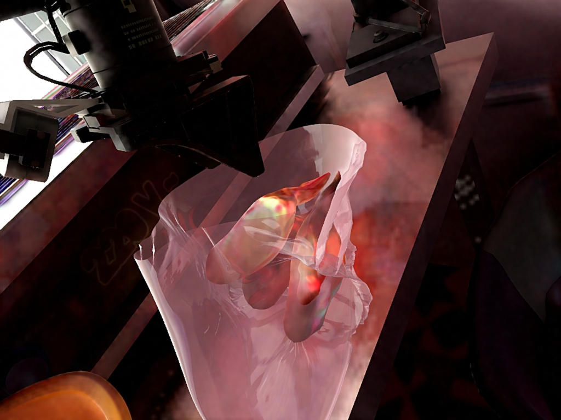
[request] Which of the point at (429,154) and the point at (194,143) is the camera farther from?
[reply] point at (429,154)
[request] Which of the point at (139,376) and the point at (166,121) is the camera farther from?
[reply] point at (139,376)
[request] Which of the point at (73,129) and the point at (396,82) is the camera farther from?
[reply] point at (396,82)
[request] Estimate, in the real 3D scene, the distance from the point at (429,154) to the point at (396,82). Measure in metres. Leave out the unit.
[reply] 0.118
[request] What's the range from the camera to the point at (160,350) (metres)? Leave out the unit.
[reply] 0.441
